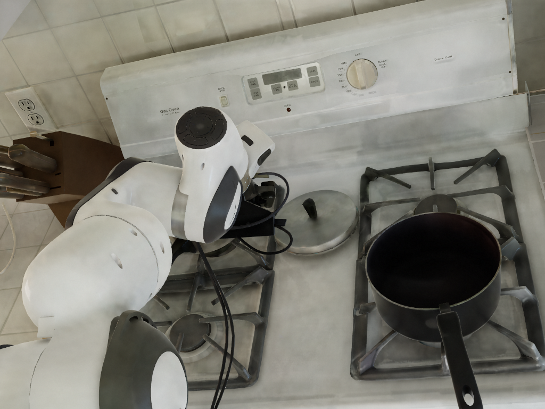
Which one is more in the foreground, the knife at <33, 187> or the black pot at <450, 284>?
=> The black pot
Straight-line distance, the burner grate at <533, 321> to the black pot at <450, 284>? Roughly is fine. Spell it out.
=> Thirteen centimetres
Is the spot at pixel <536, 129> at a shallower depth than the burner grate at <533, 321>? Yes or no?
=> No
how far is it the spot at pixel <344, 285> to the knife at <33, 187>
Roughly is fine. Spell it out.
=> Fifty-six centimetres
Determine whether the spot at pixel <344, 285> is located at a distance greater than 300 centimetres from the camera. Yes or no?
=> No
